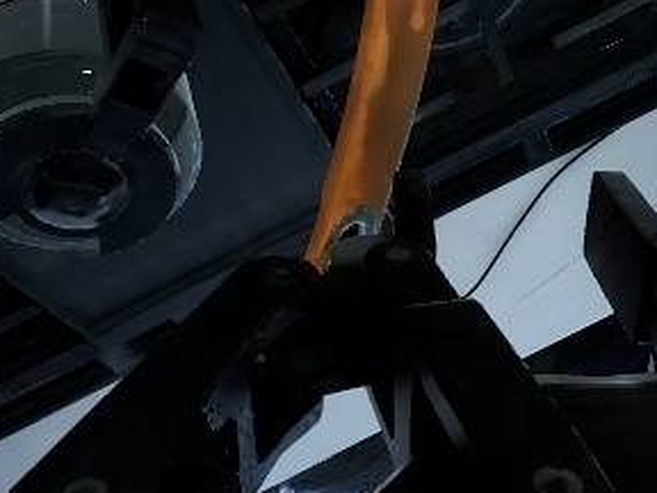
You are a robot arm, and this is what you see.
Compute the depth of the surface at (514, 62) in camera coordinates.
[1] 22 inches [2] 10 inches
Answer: 1
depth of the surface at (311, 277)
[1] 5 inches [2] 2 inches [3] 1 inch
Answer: 1
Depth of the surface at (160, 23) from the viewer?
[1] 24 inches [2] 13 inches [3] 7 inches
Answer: 2
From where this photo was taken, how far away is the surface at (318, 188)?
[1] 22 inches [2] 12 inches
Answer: 1
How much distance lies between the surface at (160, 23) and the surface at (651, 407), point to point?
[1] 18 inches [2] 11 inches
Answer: 2
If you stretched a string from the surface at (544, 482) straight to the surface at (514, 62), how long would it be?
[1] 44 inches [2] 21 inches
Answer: 2
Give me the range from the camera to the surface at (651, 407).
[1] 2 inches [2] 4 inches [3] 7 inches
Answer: 2
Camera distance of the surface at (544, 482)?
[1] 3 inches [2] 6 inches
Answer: 1
